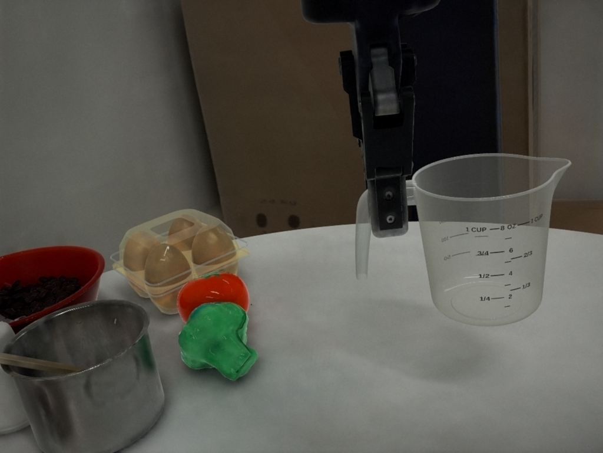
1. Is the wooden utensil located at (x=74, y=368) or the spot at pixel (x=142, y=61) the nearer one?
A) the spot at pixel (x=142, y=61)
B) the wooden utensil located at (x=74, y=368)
B)
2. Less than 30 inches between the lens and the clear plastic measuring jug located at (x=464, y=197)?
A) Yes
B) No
A)
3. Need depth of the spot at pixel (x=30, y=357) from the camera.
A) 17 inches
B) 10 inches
A)
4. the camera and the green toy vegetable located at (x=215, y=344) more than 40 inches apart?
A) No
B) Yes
A)
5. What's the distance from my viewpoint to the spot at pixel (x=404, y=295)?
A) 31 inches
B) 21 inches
B)
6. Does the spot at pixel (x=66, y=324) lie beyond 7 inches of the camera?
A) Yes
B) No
A)
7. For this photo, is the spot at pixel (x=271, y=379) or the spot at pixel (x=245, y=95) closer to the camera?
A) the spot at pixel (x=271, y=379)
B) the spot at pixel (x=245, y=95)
A)
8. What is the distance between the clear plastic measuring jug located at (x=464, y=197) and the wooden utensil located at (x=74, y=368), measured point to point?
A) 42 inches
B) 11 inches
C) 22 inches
B)
